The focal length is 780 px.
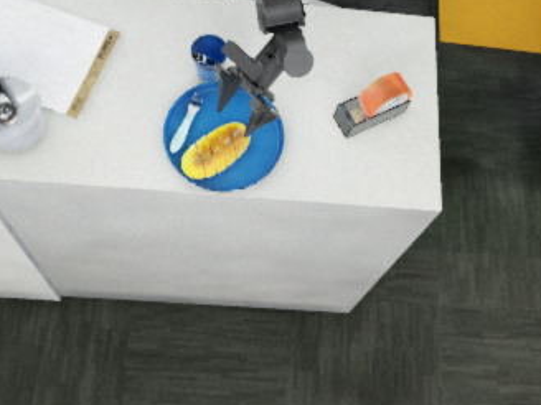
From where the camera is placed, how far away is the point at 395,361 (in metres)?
2.527

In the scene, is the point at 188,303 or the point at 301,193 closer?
the point at 301,193

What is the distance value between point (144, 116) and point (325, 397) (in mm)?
1260

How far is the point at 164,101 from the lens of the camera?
5.252 ft

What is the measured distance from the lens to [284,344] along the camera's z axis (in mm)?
2514

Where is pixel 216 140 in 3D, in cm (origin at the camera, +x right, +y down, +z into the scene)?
(-10.5, -12.2, 153.9)

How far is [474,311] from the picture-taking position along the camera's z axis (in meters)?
2.603

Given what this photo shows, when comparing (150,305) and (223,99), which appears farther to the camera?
(150,305)

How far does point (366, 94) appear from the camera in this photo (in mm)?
1544

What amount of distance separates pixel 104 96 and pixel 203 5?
30.0 cm

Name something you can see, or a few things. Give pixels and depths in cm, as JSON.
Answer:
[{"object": "grey round pot", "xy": [32, 135], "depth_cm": 150.7}, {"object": "utensil", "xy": [177, 147], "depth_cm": 155.6}]

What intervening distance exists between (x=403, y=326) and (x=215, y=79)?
1281 mm

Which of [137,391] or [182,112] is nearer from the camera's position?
[182,112]

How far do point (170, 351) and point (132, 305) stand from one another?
0.191m

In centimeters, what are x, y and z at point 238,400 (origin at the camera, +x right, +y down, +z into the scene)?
(-9.8, 61.1, 244.6)

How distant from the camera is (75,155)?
5.070 ft

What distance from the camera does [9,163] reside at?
1.528m

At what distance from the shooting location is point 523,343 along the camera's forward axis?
258.2cm
